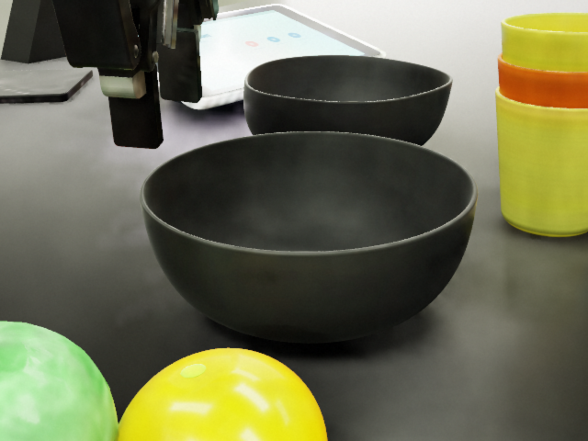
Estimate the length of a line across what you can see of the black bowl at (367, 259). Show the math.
True size ≈ 14.3 cm
Edges: (148, 237), (469, 237)
Size in the image = 469 - 148 = 321 px
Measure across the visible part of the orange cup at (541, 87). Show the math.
True size ≈ 2.0 cm
Edges: (537, 105), (545, 70)
Size in the image = √((545 - 537)² + (105 - 70)²) = 36 px
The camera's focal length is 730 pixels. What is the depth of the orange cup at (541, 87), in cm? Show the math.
Depth = focal length · true size / size in the image = 730 · 2.0 / 36 = 40.6 cm
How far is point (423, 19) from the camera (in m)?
1.22
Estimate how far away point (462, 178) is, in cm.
37.0
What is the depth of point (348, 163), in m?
0.44
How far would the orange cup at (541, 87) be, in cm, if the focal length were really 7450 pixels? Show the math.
Depth = focal length · true size / size in the image = 7450 · 2.0 / 36 = 413.9 cm
